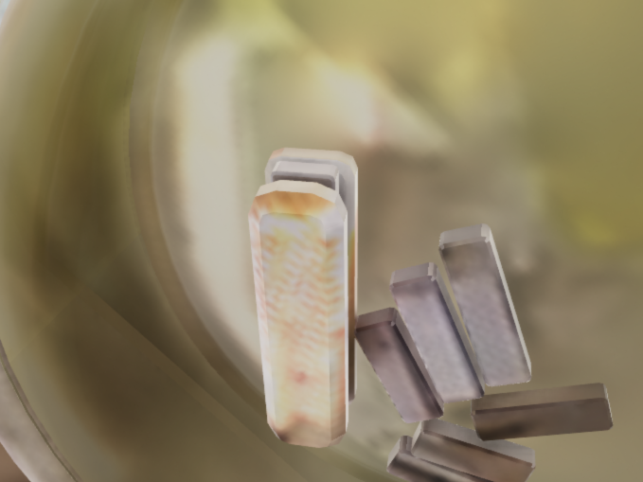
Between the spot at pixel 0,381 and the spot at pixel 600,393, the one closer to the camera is the spot at pixel 0,381.
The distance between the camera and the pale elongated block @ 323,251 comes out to 123 millimetres.
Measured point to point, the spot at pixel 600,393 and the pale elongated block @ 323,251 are 67 millimetres apart.
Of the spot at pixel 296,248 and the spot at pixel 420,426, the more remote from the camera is the spot at pixel 420,426.
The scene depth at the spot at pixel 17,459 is 131 millimetres.
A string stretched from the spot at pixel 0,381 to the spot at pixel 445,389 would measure 83 millimetres.
